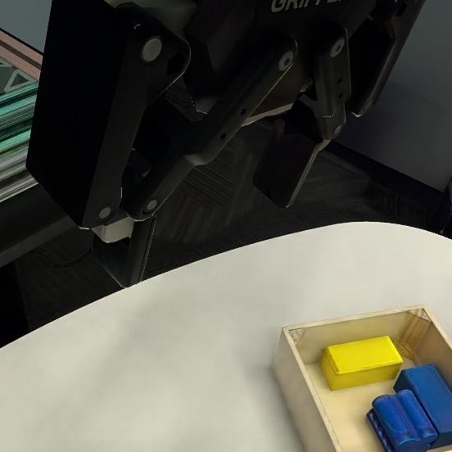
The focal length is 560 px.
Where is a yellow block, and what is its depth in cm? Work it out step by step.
Pixel: (337, 364)
Opposite edges: (320, 370), (400, 355)
Apparent size = √((400 - 320)² + (370 - 355)²) = 81 px
Physical size ≈ 6.8 cm
Depth = focal length · physical size / apparent size = 560 · 6.8 / 81 = 47.0 cm
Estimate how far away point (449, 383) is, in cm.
46.2
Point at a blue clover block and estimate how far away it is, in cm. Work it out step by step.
Pixel: (406, 420)
Opposite edges: (377, 436), (424, 412)
Apparent size = √((424 - 377)² + (436 - 412)²) = 53 px
Physical size ≈ 4.1 cm
Depth = focal length · physical size / apparent size = 560 · 4.1 / 53 = 43.3 cm
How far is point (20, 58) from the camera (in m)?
0.64
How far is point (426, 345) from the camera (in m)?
0.49
